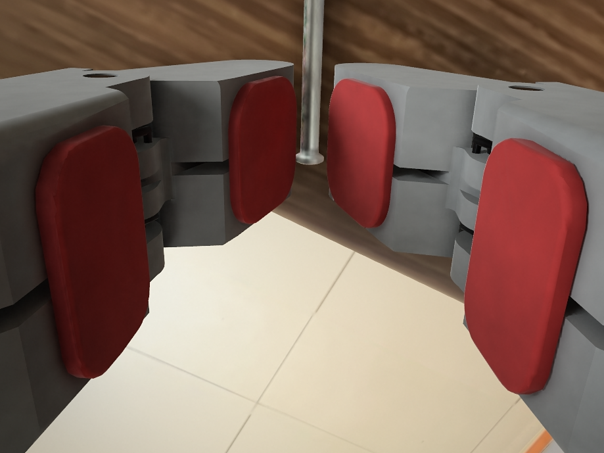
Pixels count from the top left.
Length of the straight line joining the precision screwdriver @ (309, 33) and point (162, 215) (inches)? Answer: 2.5 in
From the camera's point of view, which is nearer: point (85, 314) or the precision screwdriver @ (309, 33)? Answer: point (85, 314)
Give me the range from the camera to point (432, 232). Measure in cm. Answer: 10.8 cm
